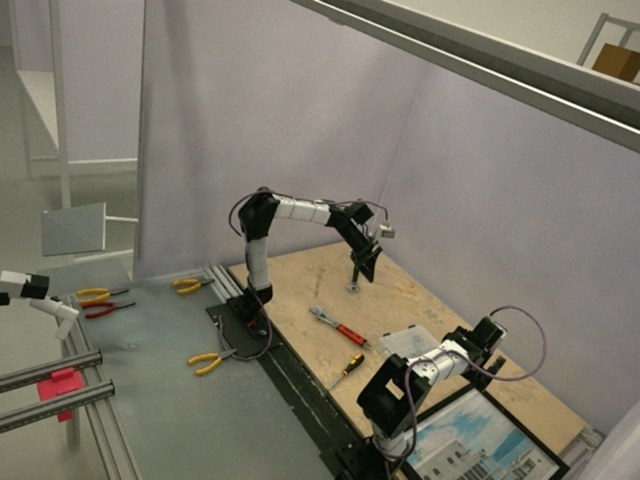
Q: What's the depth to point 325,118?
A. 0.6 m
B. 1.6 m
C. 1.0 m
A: B
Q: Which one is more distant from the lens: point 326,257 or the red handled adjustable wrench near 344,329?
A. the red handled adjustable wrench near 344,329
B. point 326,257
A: B
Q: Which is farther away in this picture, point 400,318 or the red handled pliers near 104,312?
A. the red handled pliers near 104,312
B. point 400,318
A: B
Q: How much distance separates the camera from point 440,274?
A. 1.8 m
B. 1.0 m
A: A
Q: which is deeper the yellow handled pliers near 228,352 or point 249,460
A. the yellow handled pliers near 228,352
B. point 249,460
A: A
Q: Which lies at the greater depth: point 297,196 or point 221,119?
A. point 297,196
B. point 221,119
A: A
